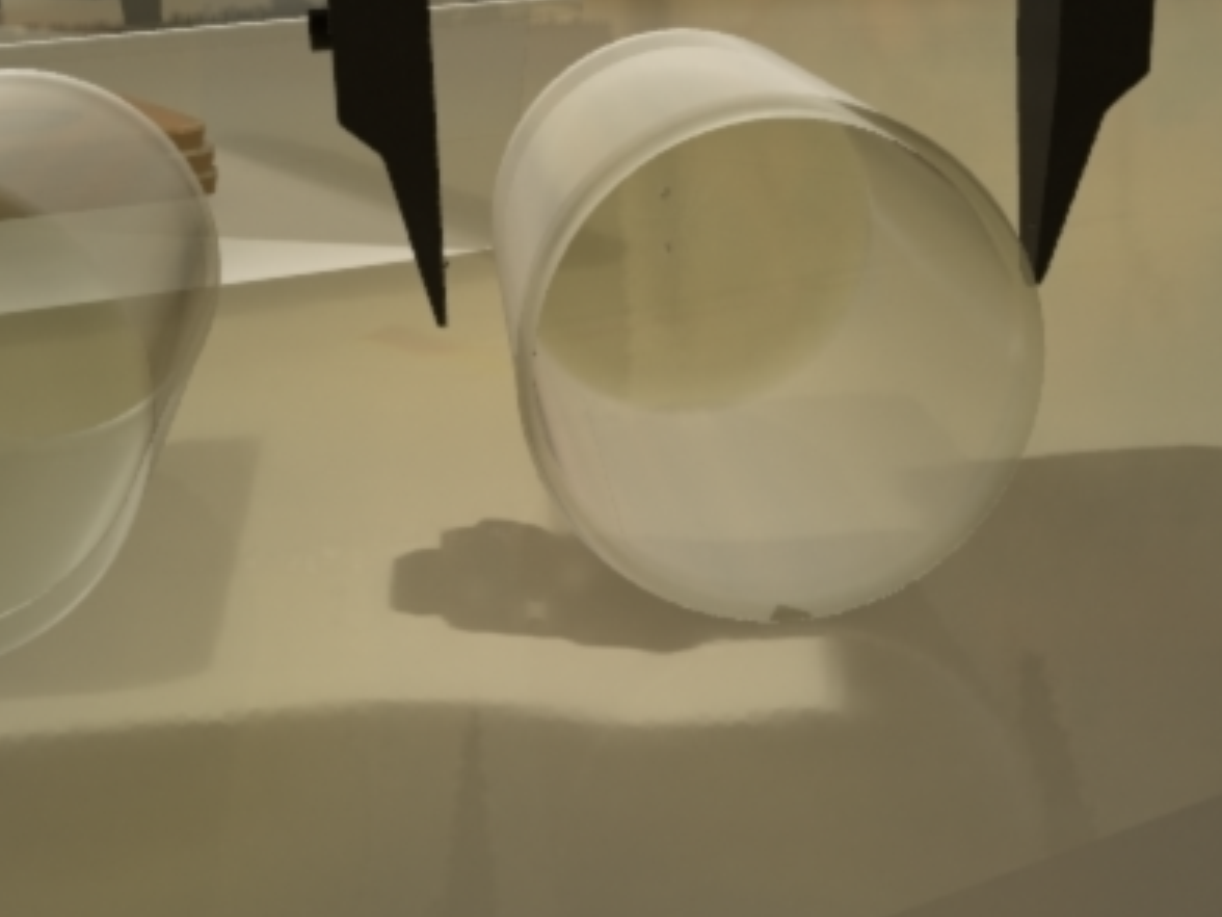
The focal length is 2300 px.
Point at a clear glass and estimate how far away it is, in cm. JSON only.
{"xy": [837, 285], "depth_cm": 37.7}
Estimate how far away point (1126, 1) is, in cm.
29.7
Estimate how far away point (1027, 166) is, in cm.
32.0
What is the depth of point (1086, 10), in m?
0.297
